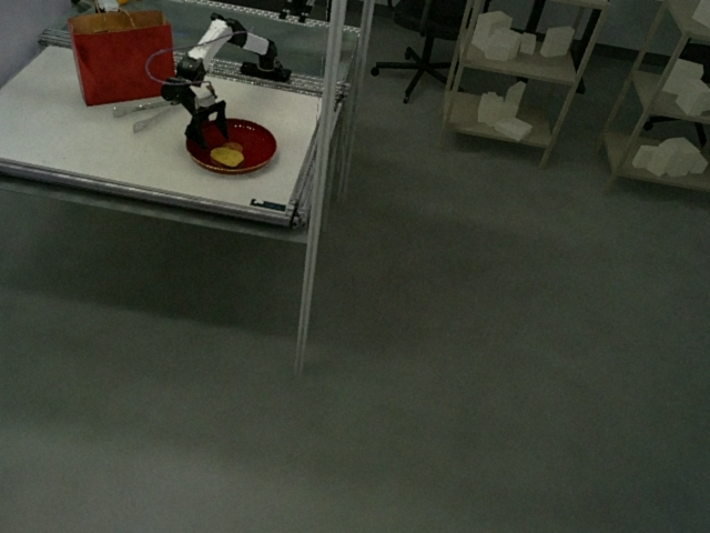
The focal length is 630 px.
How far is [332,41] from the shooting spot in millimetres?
1502

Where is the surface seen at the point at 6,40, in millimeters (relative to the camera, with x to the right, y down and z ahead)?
(-1279, -828, 2320)

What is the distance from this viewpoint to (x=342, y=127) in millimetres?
3203

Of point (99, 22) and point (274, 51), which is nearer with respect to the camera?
point (99, 22)

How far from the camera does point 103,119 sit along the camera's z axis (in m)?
2.18

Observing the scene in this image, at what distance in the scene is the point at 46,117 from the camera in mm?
2150

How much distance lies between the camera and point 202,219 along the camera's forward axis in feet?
6.57

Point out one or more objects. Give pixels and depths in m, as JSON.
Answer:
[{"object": "yellow bread slice", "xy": [232, 157], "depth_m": 2.072}]

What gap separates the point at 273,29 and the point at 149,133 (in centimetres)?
94.0

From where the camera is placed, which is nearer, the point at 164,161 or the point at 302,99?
the point at 164,161

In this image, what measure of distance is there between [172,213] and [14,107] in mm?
718

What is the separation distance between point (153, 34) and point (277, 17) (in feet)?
2.91

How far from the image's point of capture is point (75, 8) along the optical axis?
8.887 feet

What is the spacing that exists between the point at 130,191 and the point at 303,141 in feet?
2.02

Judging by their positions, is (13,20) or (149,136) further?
(13,20)

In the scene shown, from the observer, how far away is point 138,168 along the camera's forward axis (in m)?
2.02

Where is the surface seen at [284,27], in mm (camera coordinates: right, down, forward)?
(-315, -1068, 2827)

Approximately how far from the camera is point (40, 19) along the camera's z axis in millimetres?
2512
